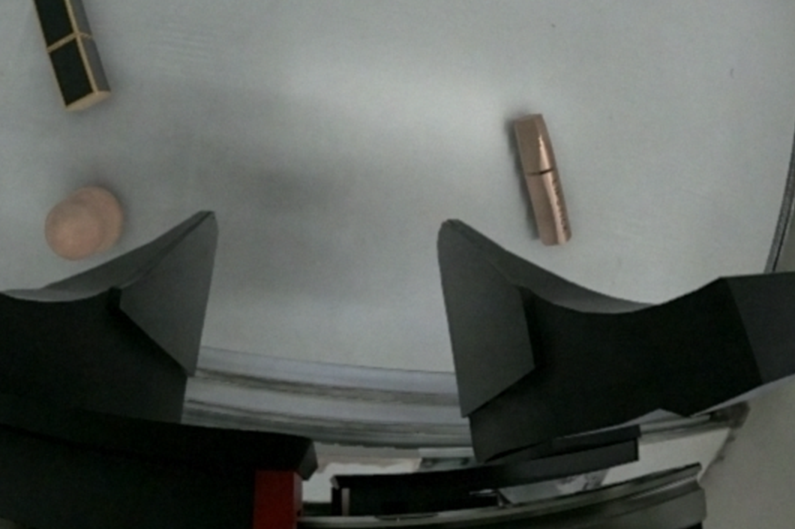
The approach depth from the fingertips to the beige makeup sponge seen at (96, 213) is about 44 millimeters.
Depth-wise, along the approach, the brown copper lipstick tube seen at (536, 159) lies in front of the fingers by 85 millimeters.
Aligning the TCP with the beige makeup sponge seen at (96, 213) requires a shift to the left.
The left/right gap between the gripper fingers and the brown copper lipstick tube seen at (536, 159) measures 118 millimeters right.
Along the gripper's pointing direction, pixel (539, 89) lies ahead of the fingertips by 129 millimeters.
